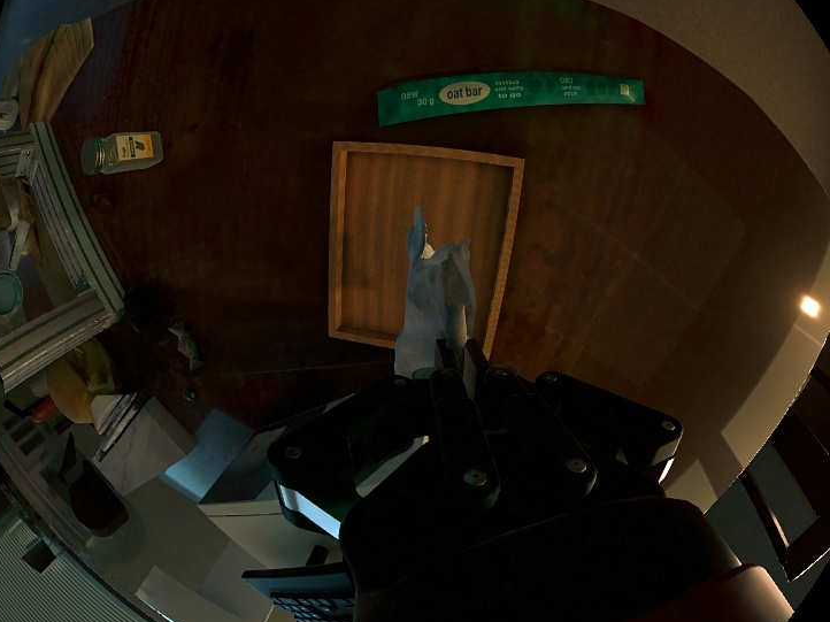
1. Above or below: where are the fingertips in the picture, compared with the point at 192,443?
above
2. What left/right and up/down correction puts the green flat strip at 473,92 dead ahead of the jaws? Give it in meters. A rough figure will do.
right: 0.04 meters, up: 0.18 meters
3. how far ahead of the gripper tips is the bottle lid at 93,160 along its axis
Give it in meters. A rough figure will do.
0.14 meters
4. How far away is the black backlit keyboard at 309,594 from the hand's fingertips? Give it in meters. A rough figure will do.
0.29 meters
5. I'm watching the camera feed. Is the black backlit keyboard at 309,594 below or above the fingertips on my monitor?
below
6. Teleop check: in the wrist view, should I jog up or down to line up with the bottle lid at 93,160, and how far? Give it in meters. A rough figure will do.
up: 0.15 meters
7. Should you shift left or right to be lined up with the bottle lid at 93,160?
left
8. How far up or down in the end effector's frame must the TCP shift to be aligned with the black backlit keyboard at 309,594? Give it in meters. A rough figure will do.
down: 0.27 meters
